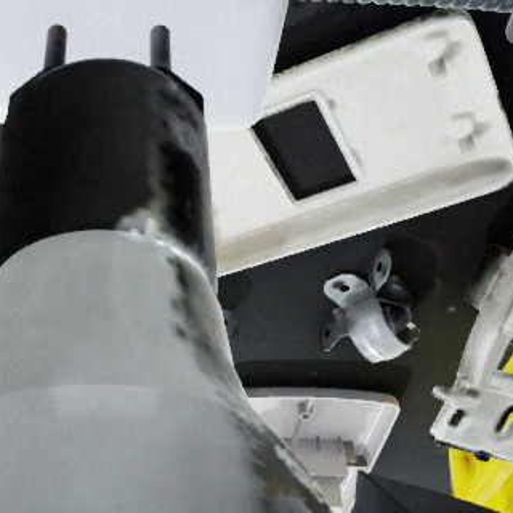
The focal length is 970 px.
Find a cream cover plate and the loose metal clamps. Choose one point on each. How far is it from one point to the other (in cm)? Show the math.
Cream cover plate: at (404, 98), depth ≈ 29.0 cm
Loose metal clamps: at (351, 290), depth ≈ 36.3 cm
Offset in the image plane ≈ 6.0 cm
Depth offset = 36.3 - 29.0 = 7.3 cm
Total distance = √(offset in the image plane² + depth offset²) = √(6.0² + 7.3²) = 9.4 cm
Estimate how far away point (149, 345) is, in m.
0.11
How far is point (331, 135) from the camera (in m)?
0.30
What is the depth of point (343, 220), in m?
0.33
